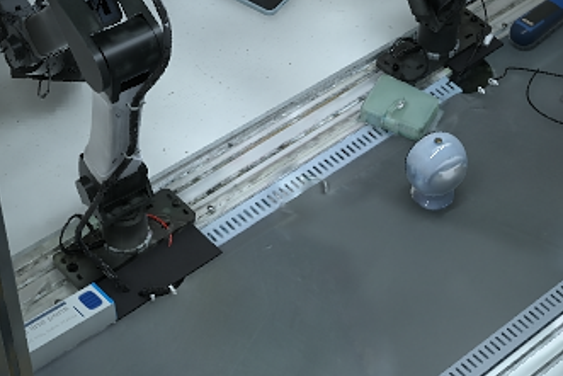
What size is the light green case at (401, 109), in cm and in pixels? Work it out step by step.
Actual size ≈ 10.6 cm
Edge pixels: (367, 94), (431, 123)
Apparent size = √((431 − 367)² + (123 − 94)²) = 70 px
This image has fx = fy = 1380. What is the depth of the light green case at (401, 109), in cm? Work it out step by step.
Distance = focal length × actual size / apparent size = 1380 × 10.6 / 70 = 209.0 cm
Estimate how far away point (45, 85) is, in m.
2.071
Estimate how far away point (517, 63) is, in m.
2.164
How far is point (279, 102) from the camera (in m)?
2.080
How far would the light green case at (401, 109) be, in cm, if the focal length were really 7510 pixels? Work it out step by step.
Distance = focal length × actual size / apparent size = 7510 × 10.6 / 70 = 1137.2 cm
